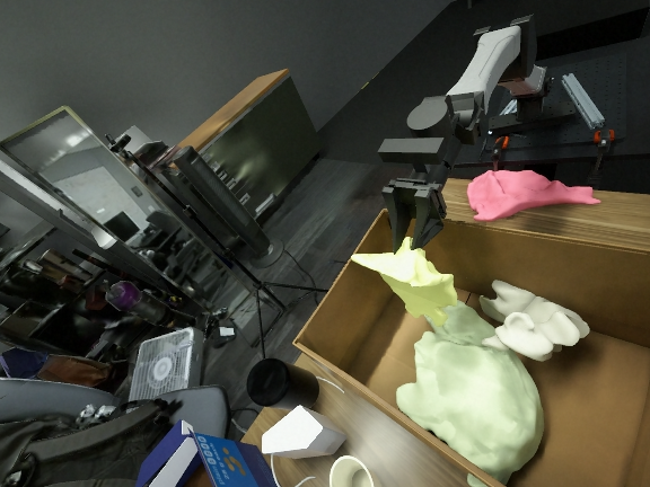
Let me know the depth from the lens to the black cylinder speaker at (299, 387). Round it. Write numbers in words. fifty-nine centimetres
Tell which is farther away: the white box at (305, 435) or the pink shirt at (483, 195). the pink shirt
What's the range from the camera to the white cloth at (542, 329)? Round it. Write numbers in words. fifty-one centimetres
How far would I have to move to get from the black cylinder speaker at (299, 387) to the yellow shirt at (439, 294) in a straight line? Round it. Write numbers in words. thirty-six centimetres
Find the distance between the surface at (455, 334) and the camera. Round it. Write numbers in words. sixty-one centimetres
